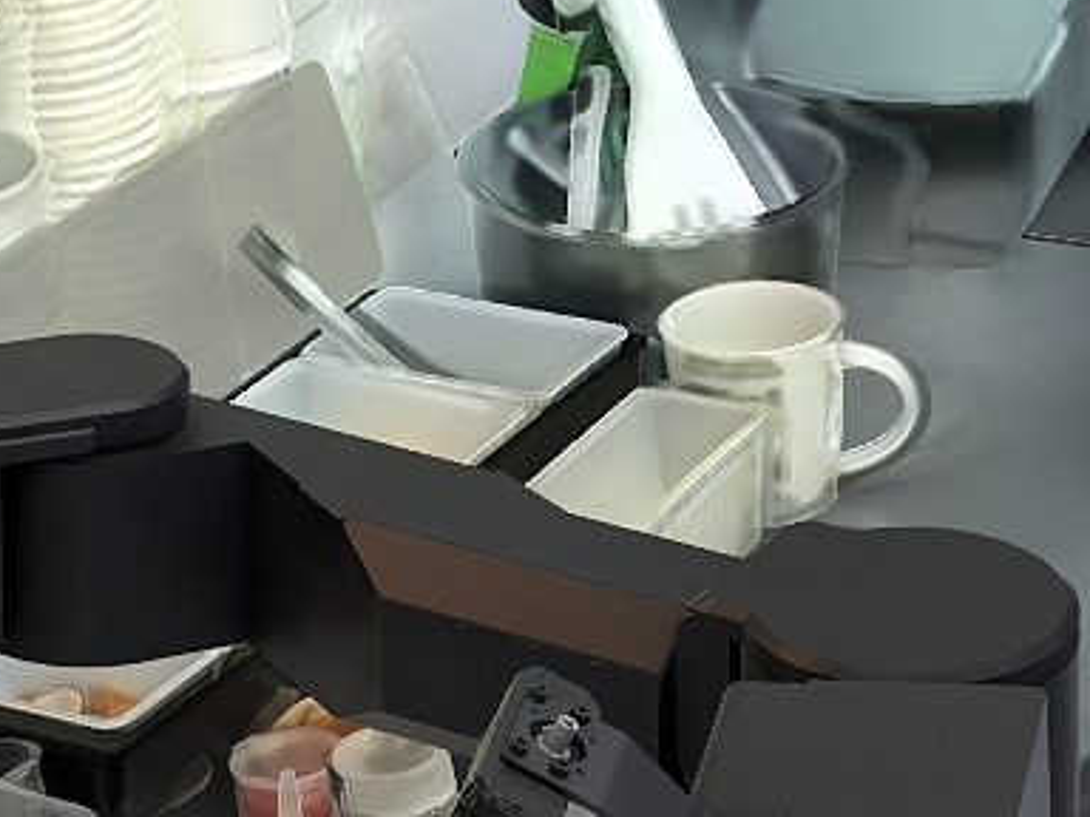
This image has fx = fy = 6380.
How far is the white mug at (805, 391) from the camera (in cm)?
316.2
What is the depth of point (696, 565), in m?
2.332
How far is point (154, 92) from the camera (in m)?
3.060
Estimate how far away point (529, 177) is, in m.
3.271
